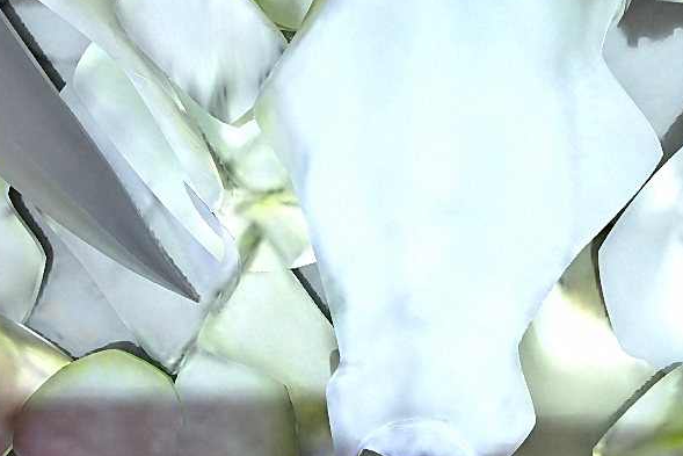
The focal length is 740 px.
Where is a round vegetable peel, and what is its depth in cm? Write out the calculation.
Pixel: (93, 433)
Endpoints: (12, 444), (183, 408)
Size in pixels = sqrt((183 - 12)^2 + (444 - 408)^2) = 175 px
Physical size ≈ 4.1 cm
Depth = focal length * physical size / size in pixels = 740 * 4.1 / 175 = 17.3 cm
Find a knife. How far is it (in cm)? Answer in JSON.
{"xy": [34, 137], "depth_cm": 16.1}
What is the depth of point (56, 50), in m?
0.168
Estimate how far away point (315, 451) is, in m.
0.190
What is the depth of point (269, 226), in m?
0.160
